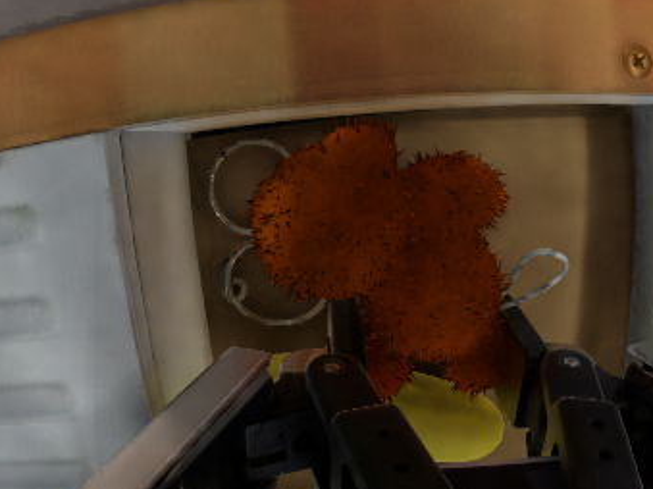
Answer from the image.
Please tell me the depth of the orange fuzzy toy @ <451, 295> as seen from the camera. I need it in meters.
0.135

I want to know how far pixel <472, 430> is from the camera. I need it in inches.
7.3

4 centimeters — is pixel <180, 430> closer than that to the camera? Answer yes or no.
no

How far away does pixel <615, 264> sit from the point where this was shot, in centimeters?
19.7

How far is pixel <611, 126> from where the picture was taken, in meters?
0.187

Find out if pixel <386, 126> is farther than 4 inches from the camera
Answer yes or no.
yes

